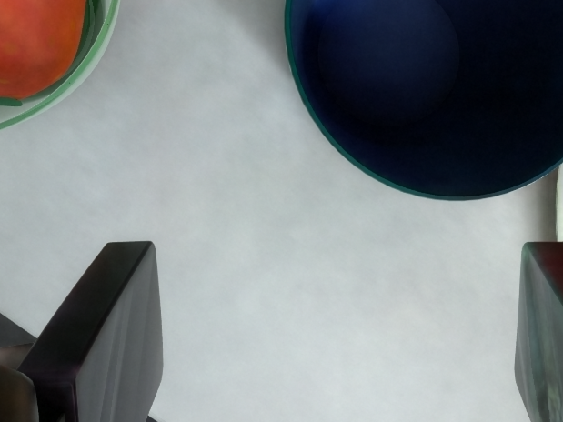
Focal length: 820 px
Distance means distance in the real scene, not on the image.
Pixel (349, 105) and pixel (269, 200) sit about 1.5 inches from each other.
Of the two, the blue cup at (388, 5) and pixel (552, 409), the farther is the blue cup at (388, 5).
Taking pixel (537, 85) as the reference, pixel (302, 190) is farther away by 1.8 inches.
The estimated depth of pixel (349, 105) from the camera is 9.9 inches.
